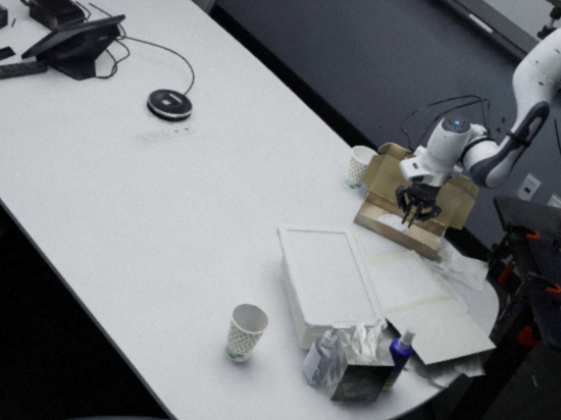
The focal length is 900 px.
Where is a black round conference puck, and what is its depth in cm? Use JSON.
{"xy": [165, 99], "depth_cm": 267.1}
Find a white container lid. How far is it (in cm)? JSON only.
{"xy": [342, 272], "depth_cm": 216.6}
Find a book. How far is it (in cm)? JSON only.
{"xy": [441, 329], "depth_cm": 222.3}
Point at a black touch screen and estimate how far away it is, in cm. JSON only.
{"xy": [66, 50], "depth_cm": 264.4}
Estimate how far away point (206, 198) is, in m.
2.43
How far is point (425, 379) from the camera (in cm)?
214.8
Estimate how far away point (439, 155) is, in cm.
223.0
